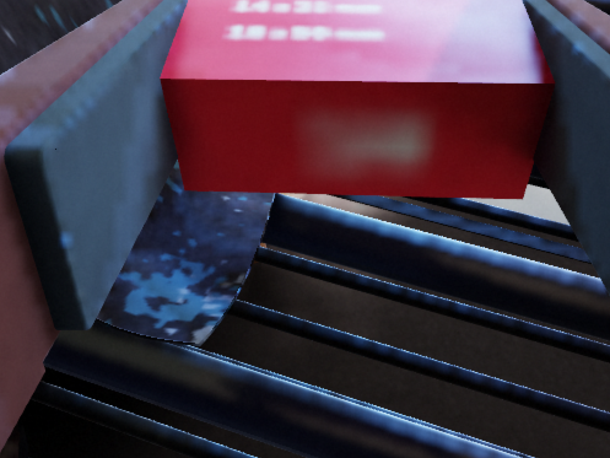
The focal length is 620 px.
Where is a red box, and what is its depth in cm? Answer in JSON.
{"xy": [275, 43], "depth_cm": 8.7}
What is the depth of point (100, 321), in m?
0.130
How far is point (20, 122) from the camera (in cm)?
5.2
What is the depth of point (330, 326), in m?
0.682
